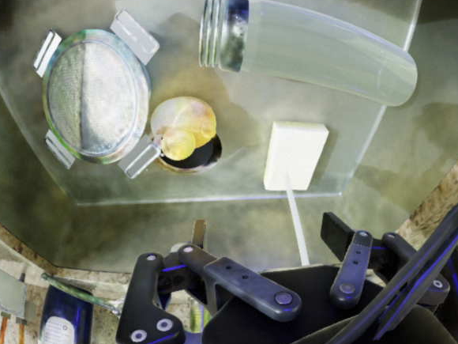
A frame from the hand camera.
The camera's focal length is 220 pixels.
Is the yellow toy animal near (x=171, y=125) leftward or rightward of the gripper? -> Left.
How far above or below the gripper's pointing line is the yellow toy animal near (x=171, y=125) in the wrist camera image in centimeters? -> 7.2 cm up.
How big is the gap between the gripper tips and the blue clear bottle near (x=71, y=325) in centimeters? -> 37.5 cm.
Pixel (x=19, y=218) vs the sponge near (x=300, y=140), closer to tool tip? -> The sponge near (x=300, y=140).
Horizontal and vertical move so the jaws point at pixel (x=44, y=323) in centimeters? -> 35.8 cm to the left, then 22.4 cm down.
If the end effector travels 5 cm straight along where it's pointed, does it stop short of the yellow toy animal near (x=171, y=125)? (Y/N) -> Y.
